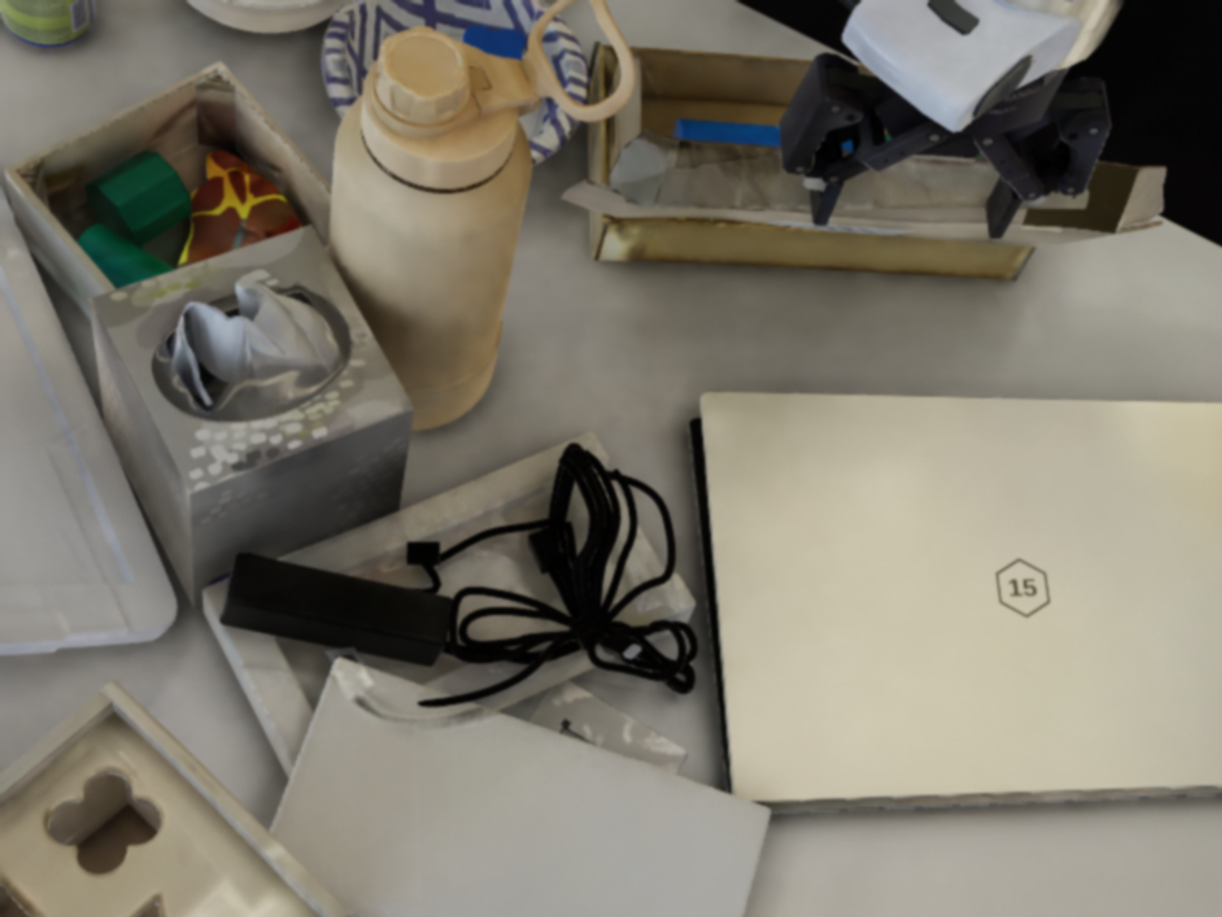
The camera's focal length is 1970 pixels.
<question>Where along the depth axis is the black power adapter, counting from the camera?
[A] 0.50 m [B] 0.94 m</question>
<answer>B</answer>
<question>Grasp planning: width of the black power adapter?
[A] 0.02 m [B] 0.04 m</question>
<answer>B</answer>
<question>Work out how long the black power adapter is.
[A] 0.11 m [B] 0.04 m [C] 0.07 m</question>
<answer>A</answer>
